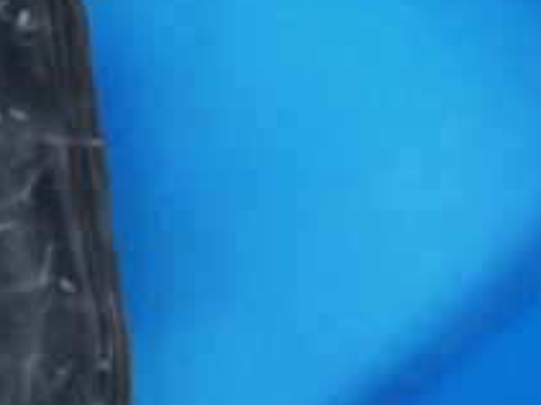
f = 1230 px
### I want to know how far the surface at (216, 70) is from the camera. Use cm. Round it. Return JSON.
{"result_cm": 20}

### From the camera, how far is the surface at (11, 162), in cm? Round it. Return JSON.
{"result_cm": 16}

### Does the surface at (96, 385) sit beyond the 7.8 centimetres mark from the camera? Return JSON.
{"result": true}

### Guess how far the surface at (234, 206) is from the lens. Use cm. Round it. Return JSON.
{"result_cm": 20}

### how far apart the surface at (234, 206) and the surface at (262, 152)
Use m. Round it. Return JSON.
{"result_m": 0.01}

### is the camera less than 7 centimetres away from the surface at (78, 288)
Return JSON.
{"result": false}

